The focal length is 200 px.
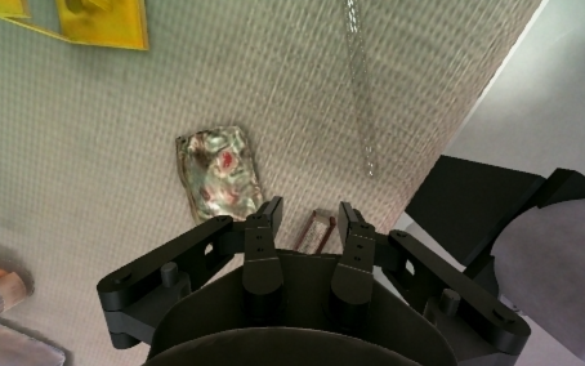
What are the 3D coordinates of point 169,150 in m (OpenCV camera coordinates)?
(-0.151, -0.042, 0.256)

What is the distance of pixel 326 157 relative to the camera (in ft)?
0.766

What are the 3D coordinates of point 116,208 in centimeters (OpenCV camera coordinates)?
(-24.1, 3.4, 28.9)

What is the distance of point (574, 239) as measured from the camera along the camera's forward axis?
171mm

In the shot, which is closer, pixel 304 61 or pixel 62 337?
pixel 304 61

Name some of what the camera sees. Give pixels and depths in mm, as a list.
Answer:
- clear test tube [351,21]: 178 mm
- clear jar [10,290]: 322 mm

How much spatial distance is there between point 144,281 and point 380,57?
0.253 m

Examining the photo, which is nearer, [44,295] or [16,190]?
[16,190]

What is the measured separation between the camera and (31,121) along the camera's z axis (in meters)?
0.269

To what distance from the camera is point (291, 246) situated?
272 millimetres

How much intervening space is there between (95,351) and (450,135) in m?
0.664

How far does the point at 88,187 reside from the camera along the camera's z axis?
0.937 ft

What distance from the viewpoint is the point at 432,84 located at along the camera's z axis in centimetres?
19.9

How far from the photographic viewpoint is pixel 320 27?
0.199 meters

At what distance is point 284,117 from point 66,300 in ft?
1.547

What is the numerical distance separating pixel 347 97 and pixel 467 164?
0.266 meters

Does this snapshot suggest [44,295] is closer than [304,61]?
No

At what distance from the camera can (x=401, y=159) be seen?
223 millimetres
